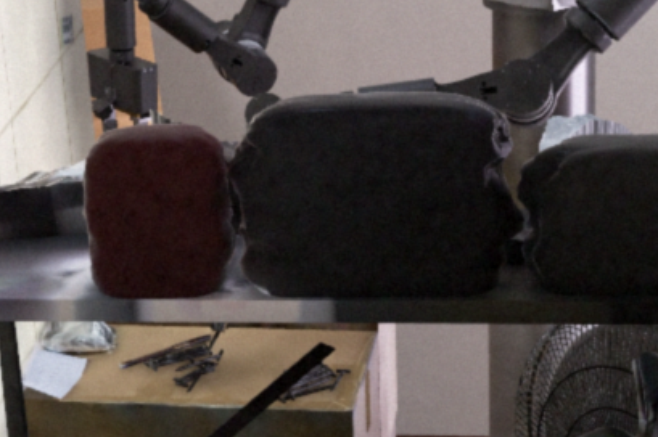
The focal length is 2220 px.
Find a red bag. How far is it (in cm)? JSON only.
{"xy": [139, 187], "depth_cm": 228.1}
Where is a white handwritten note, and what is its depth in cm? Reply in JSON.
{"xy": [52, 379], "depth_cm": 290.2}
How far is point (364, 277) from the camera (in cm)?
228.1
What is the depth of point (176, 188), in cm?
227.9
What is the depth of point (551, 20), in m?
3.328
